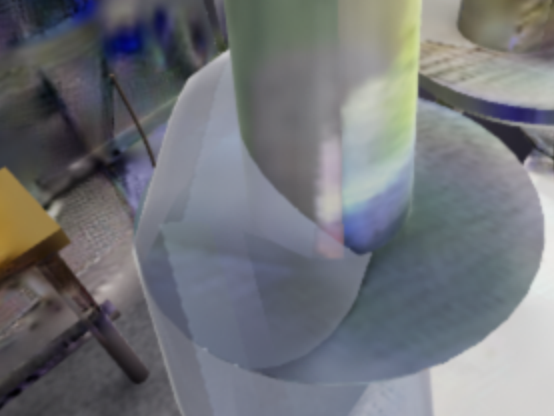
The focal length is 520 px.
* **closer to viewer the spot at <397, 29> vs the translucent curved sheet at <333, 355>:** The spot at <397, 29>
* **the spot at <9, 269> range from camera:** 0.979 m
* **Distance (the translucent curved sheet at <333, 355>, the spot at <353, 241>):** 0.032 m
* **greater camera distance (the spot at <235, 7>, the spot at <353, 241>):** The spot at <353, 241>
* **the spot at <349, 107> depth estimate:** 0.114 m
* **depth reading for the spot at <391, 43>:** 0.106 m
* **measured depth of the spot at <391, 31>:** 0.104 m
